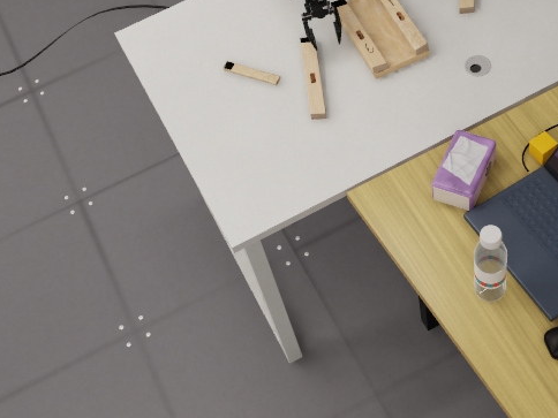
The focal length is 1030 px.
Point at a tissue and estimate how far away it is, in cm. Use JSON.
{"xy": [459, 165], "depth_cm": 210.5}
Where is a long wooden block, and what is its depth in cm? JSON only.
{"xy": [313, 75], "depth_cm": 235.6}
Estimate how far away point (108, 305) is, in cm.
294.7
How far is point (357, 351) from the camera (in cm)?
277.4
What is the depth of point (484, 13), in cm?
241.2
